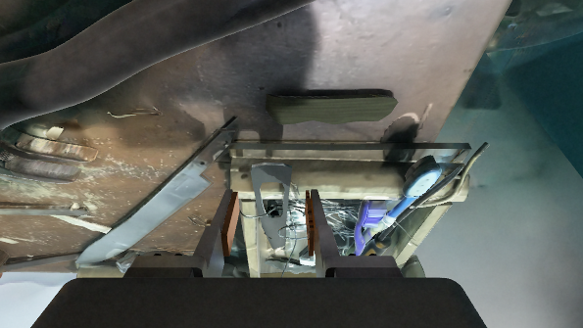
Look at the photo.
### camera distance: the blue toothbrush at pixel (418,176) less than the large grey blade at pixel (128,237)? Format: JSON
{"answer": true}

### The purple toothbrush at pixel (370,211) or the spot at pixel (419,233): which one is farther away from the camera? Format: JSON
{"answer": "spot at pixel (419,233)"}

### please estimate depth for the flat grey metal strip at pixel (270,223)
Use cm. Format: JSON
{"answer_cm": 25.0}

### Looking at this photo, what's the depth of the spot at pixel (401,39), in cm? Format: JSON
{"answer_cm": 16.4}

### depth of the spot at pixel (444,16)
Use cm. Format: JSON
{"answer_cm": 15.5}

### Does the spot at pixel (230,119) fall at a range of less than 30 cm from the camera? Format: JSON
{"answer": true}

